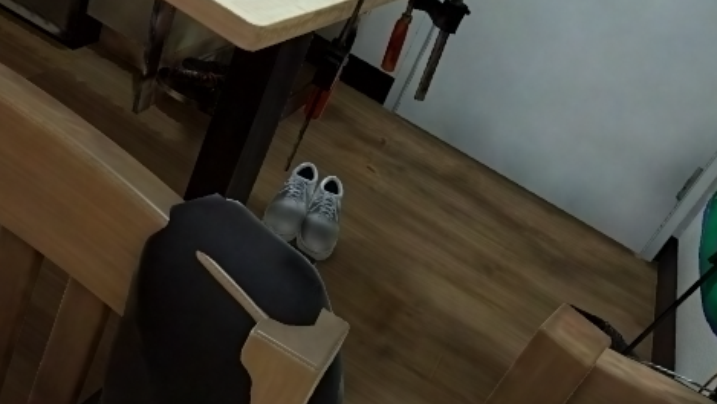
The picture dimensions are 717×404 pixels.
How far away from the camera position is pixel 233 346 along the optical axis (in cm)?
33.0

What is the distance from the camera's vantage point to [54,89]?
76.49 inches

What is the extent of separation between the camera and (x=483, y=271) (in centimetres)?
201.7

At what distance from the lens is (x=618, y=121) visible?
2286 millimetres

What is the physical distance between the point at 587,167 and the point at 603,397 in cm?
207.6

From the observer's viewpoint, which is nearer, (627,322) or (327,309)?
(327,309)

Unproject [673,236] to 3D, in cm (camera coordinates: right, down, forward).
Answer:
(99.7, 10.9, 238.5)

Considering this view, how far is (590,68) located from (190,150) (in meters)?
1.174

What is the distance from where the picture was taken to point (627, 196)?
2367 mm

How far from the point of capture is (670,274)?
2233 mm

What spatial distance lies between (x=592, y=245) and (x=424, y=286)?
2.453 feet

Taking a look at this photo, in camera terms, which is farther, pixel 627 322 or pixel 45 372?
pixel 627 322

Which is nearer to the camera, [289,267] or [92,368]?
[289,267]

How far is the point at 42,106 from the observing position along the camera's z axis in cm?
37.3

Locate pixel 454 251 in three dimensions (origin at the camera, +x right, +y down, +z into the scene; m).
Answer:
(0.256, 0.132, 2.040)

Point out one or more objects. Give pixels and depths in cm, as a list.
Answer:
- pale trainer (312, 237): 178.7 cm
- black cap (173, 360): 33.9 cm

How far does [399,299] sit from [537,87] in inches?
35.83

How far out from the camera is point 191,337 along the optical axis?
33.5cm
